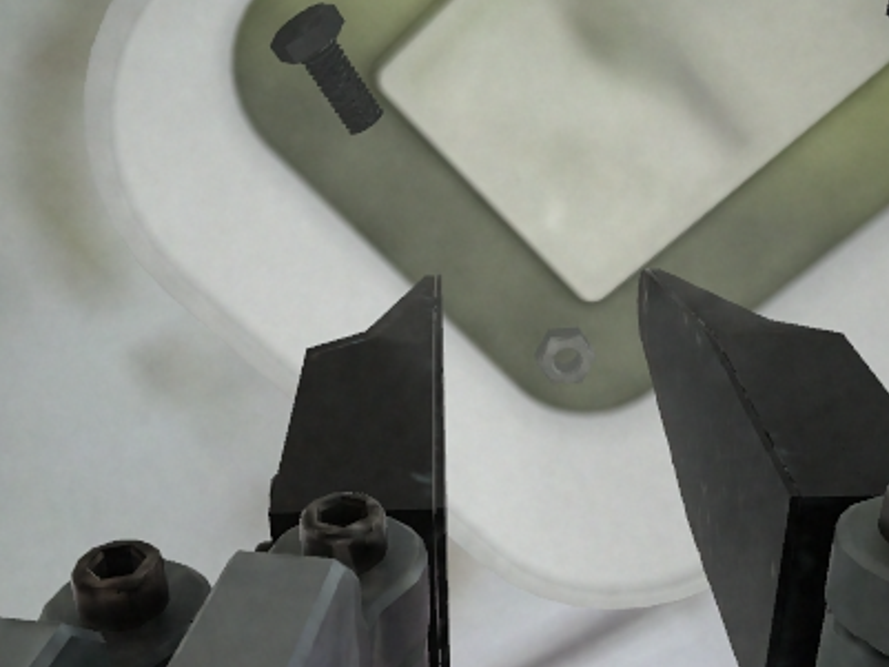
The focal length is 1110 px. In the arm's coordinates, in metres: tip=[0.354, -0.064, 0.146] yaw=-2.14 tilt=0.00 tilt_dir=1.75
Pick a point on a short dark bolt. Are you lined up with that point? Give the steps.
Short dark bolt: pixel (340, 78)
Going straight down, the gripper lands at: (507, 139)
Offset right in the image ≈ -0.028 m
Offset up in the image ≈ 0.013 m
Image right, in the arm's axes = (cos(yaw), sin(yaw)) = (cos(-2.14), sin(-2.14)) = (-0.539, -0.842)
Image up, in the arm's axes = (-sin(yaw), cos(yaw)) = (0.842, -0.539)
Move = offset right × image right + offset up × image up = -0.028 × (-0.539, -0.842) + 0.013 × (0.842, -0.539) = (0.026, 0.017) m
New position = tip + move = (0.354, -0.064) + (0.026, 0.017) = (0.380, -0.047) m
Length of the move = √(0.026² + 0.017²) = 0.031 m
Lined up (within 0.02 m)? 0.031 ≥ 0.02, so no
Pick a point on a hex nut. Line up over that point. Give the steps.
Hex nut: pixel (579, 371)
Going straight down, the gripper lands at: (507, 139)
Offset right in the image ≈ 0.014 m
Offset up in the image ≈ -0.044 m
Image right, in the arm's axes = (cos(yaw), sin(yaw)) = (cos(-2.14), sin(-2.14)) = (-0.539, -0.842)
Image up, in the arm's axes = (-sin(yaw), cos(yaw)) = (0.842, -0.539)
Move = offset right × image right + offset up × image up = 0.014 × (-0.539, -0.842) + (-0.044) × (0.842, -0.539) = (-0.045, 0.012) m
New position = tip + move = (0.354, -0.064) + (-0.045, 0.012) = (0.309, -0.052) m
Length of the move = √((-0.045)² + 0.012²) = 0.047 m
Lined up before the move (within 0.02 m)? 0.047 ≥ 0.02, so no
